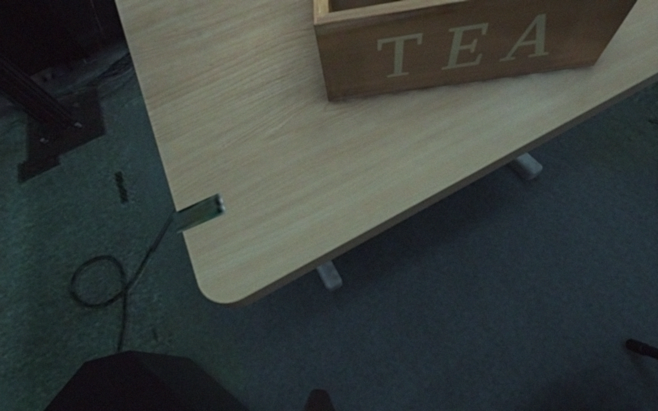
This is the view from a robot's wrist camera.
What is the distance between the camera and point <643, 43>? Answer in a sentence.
Point <643, 43> lies at roughly 0.274m from the camera.
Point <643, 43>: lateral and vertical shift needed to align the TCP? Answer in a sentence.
To face point <643, 43> head-on, the hand should translate 0.278m right and 0.151m up.
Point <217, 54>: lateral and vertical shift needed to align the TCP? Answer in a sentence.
In the plane perpendicular to the gripper's axis, the tool must move to align with point <217, 54> by 0.114m left and 0.160m up.
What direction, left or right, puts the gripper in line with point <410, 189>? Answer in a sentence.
In this image, point <410, 189> sits on the gripper's right.
